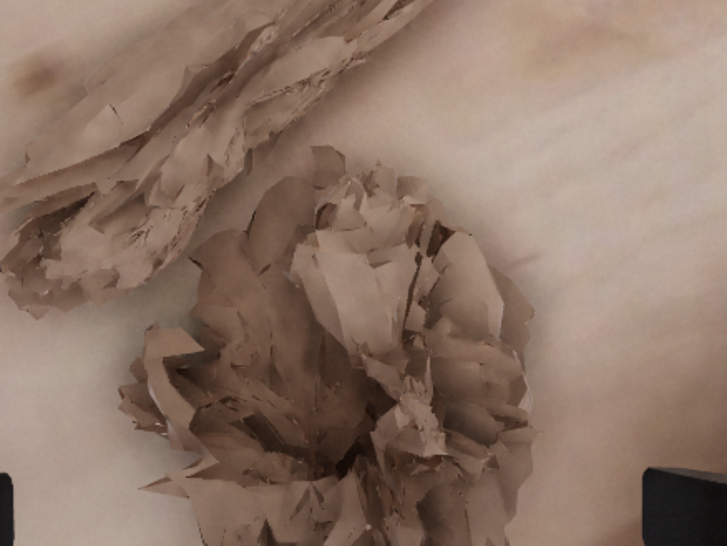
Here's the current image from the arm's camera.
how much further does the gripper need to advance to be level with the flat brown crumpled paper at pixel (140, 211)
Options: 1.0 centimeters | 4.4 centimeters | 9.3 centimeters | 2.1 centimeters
2.1 centimeters
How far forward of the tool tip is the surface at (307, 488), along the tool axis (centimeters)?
1.4 centimeters
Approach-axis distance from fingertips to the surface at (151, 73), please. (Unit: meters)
0.025 meters
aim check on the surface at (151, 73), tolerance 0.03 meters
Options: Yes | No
No
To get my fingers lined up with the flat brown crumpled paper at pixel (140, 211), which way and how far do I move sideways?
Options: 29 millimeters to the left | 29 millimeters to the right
29 millimeters to the left
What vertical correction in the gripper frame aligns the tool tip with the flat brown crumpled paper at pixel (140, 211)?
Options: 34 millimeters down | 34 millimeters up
34 millimeters up
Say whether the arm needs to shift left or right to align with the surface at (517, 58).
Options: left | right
right
